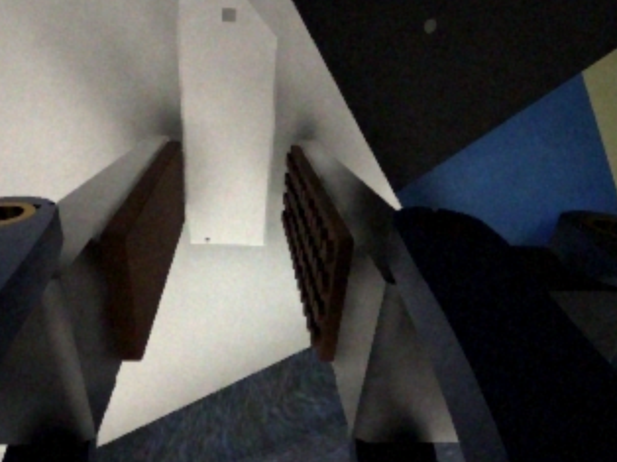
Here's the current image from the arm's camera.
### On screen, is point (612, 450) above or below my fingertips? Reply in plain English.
Point (612, 450) appears below the fingertips in the photo.

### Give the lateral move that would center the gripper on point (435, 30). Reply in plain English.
Probably 20.0cm right.

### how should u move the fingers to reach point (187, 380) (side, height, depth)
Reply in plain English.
2.0cm left, 8.3cm down and 1.9cm forward in the gripper frame.

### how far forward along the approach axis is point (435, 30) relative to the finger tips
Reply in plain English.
Still 36.8cm.

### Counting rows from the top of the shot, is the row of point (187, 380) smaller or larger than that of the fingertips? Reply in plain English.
The row number is larger for point (187, 380).

